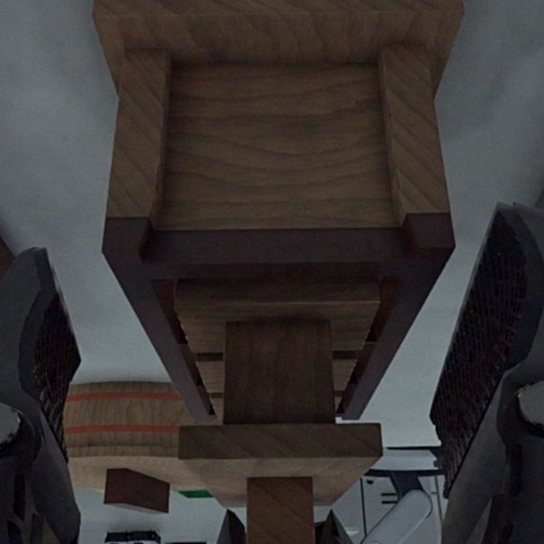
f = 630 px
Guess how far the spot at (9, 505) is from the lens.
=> About 7.5 cm.
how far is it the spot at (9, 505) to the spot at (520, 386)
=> ~6.8 cm
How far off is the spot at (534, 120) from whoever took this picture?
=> 16.9 cm, roughly.
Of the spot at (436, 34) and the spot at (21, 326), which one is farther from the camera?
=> I think the spot at (436, 34).
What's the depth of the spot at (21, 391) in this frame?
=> It's roughly 9.6 cm from the lens.
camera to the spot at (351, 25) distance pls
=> Somewhere near 12.5 cm.
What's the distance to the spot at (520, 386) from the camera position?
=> About 8.7 cm.
